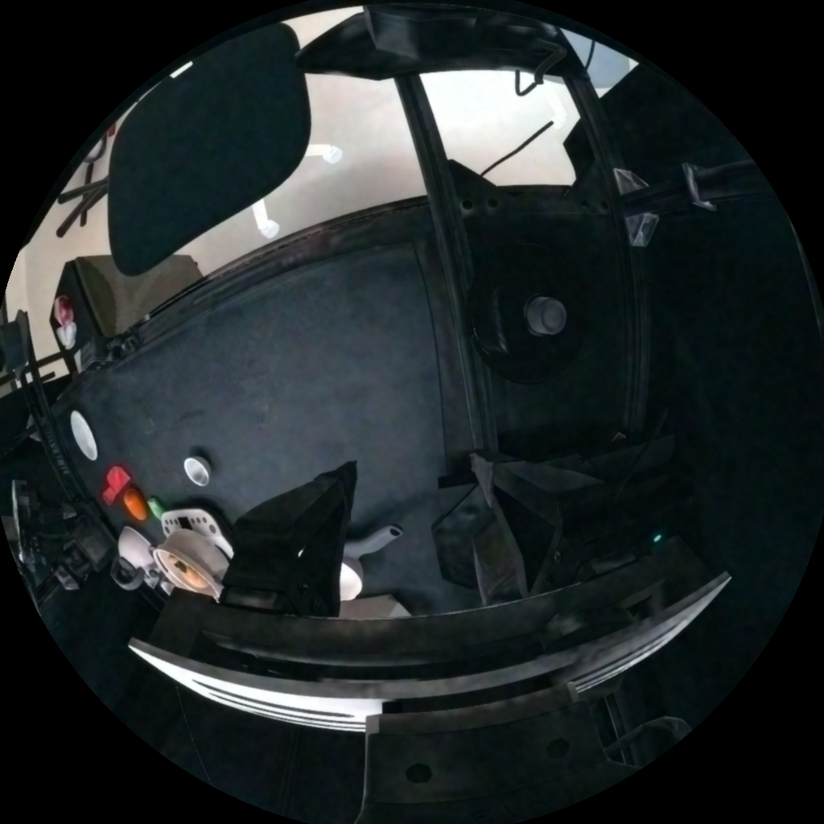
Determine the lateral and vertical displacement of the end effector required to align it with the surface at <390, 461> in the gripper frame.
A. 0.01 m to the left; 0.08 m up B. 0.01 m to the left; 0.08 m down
B
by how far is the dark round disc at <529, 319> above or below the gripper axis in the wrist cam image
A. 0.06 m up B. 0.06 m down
A
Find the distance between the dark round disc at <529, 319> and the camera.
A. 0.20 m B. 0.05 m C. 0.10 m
A
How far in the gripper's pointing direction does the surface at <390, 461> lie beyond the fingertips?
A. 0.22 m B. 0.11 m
B
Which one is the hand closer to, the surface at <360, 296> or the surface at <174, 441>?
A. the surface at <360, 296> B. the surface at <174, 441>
A
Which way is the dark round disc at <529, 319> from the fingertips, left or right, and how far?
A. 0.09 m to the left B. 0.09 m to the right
B
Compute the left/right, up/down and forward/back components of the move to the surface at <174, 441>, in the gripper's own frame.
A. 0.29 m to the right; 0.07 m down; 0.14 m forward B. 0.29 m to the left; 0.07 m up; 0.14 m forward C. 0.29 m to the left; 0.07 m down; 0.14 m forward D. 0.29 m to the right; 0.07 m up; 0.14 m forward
C
